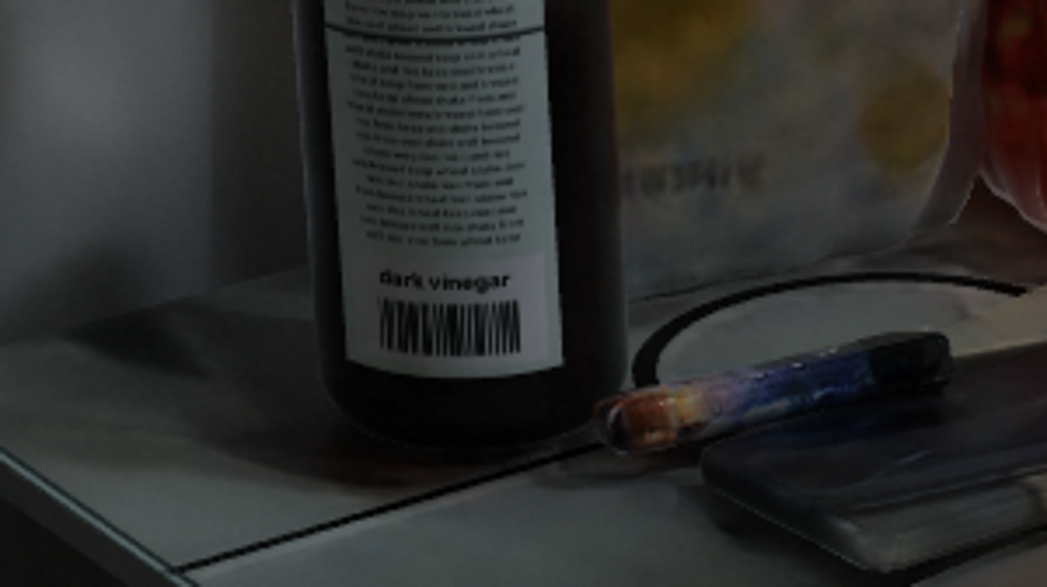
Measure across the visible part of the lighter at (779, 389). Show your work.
Real size: about 8.6 cm
Opposite edges: (597, 429), (949, 352)
Size in pixels = sqrt((949 - 597)^2 + (429 - 352)^2) = 360 px
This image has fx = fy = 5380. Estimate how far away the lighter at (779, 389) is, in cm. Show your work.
Distance = focal length * real size / size in pixels = 5380 * 8.6 / 360 = 128.5 cm
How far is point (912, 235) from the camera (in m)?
1.417
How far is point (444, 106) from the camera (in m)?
1.257
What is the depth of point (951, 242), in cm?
141.1
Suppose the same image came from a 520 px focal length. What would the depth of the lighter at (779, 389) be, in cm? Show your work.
Distance = focal length * real size / size in pixels = 520 * 8.6 / 360 = 12.4 cm
